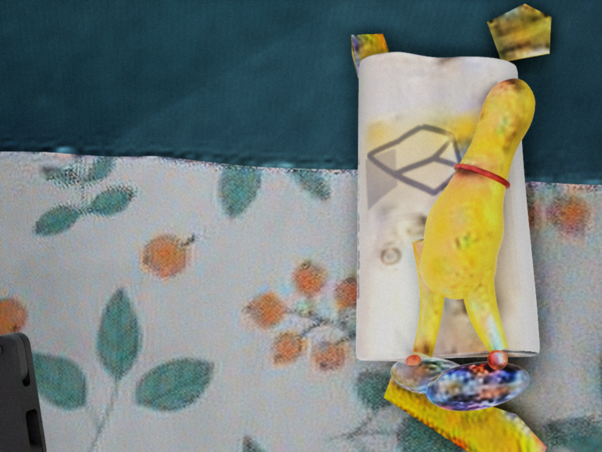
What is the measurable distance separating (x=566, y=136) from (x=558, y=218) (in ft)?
0.146

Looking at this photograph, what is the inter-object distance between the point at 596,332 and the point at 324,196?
6.32 inches

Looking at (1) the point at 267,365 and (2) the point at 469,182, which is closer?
(2) the point at 469,182

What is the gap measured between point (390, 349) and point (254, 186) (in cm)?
12.9

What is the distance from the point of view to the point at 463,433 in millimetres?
802

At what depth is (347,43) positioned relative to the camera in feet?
2.826

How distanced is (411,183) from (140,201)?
16.1cm

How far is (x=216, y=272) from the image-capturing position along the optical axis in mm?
854

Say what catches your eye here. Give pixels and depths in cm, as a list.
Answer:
- yellow rubber chicken (452, 242): 76.0 cm

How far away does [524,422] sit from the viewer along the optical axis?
793mm

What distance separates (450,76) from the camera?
80.3cm

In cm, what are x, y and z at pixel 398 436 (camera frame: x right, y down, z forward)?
(5.1, 11.0, 82.3)

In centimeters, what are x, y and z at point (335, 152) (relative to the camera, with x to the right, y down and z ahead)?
(1.9, -4.0, 85.4)

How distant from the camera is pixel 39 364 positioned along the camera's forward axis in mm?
866

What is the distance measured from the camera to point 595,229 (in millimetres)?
819

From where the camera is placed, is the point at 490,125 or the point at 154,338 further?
the point at 154,338

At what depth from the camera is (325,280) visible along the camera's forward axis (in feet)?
2.765

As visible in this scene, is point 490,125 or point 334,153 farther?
point 334,153
